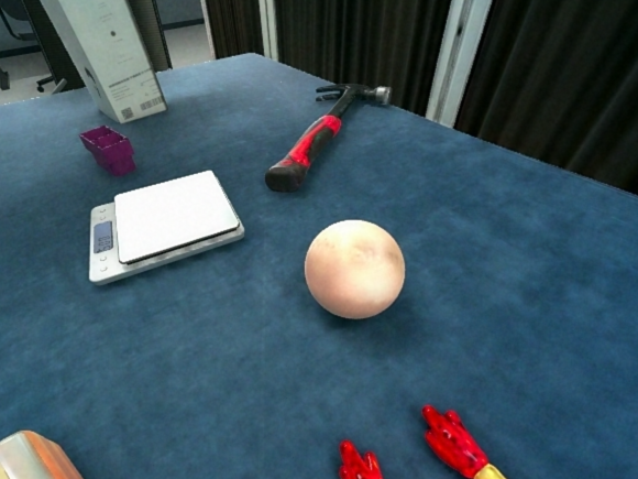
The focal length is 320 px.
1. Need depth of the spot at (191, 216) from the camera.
Looks like 10.4 inches.
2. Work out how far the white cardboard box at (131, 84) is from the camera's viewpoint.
About 16.9 inches.
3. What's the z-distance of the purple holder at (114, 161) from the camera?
Around 12.9 inches.
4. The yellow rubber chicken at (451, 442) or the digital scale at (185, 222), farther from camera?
The digital scale is farther.
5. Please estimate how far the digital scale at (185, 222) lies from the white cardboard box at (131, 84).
The distance is about 12.3 inches.
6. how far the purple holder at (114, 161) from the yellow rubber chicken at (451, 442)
Just about 15.0 inches.
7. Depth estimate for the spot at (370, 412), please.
The depth is 6.9 inches.
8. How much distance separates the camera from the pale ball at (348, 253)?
It's about 7.1 inches away.
